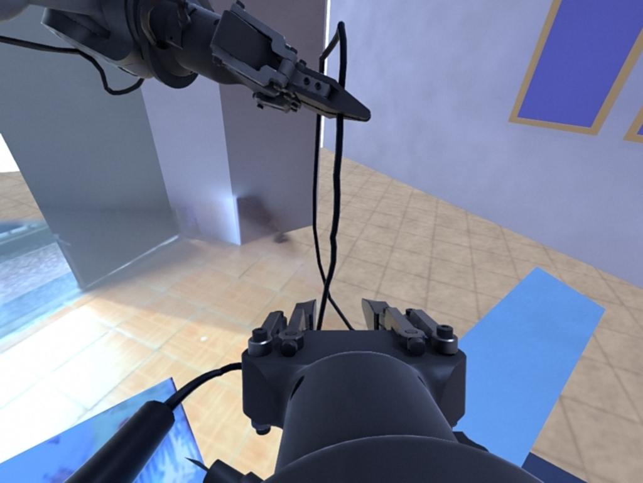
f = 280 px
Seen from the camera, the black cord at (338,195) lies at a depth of 23.5 centimeters.
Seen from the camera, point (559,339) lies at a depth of 31.3 centimeters.
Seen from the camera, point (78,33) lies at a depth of 25.1 centimeters.
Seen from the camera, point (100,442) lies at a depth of 19.0 centimeters.
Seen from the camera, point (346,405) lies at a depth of 6.4 centimeters.
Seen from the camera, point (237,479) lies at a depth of 6.5 centimeters.
